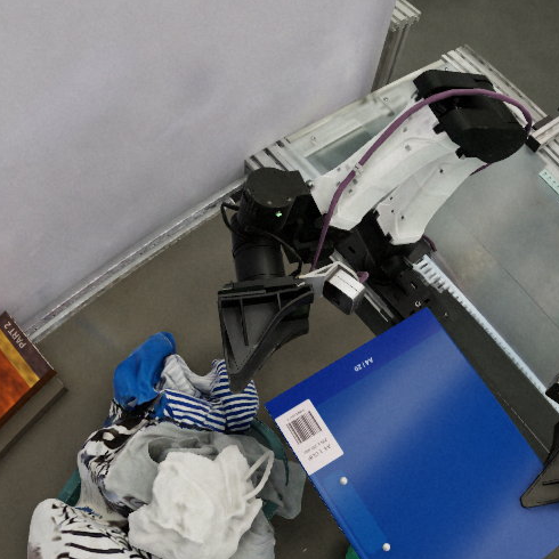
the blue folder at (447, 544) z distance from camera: 542 millimetres
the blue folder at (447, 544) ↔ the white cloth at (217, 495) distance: 270 millimetres
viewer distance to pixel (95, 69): 663 millimetres
